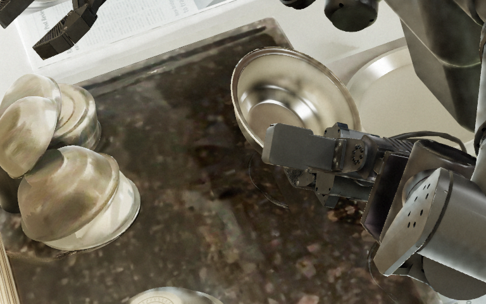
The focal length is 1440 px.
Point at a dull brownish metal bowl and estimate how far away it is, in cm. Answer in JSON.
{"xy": [50, 214], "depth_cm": 191.3}
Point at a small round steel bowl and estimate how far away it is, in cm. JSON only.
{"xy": [33, 128], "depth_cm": 192.3}
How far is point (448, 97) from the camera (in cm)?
174.5
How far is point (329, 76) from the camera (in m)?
1.92
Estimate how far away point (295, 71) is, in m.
1.92
